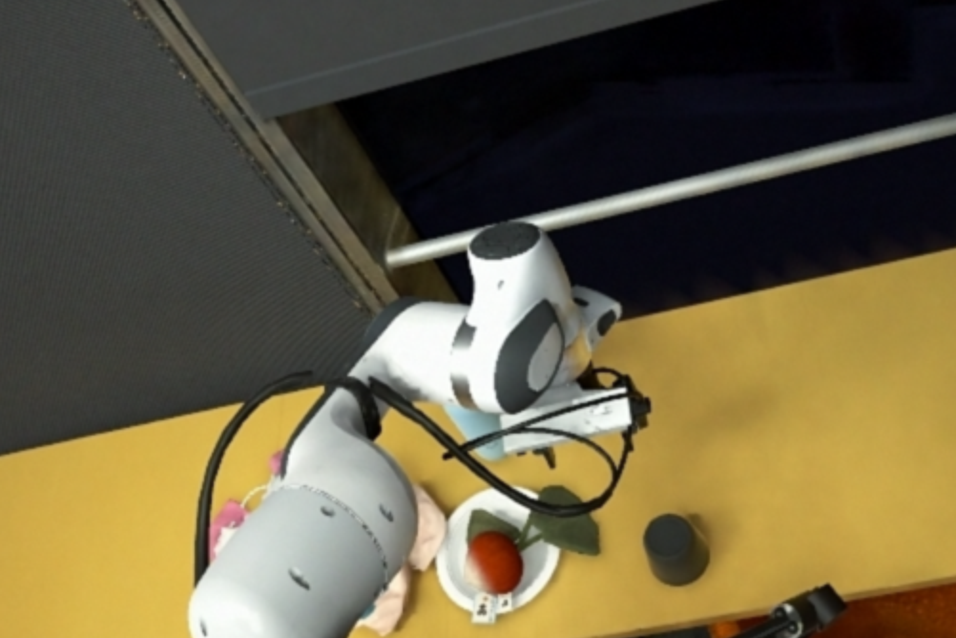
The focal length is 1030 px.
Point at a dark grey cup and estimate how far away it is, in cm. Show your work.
Location: (682, 558)
Endpoints: (676, 513), (676, 585)
Size in pixels = 585 - 513 = 72 px
Actual size ≈ 9.3 cm
Depth = focal length · actual size / size in pixels = 1030 · 9.3 / 72 = 133.0 cm
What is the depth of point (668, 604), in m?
1.292
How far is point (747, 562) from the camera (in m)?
1.298
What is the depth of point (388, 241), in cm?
155.8
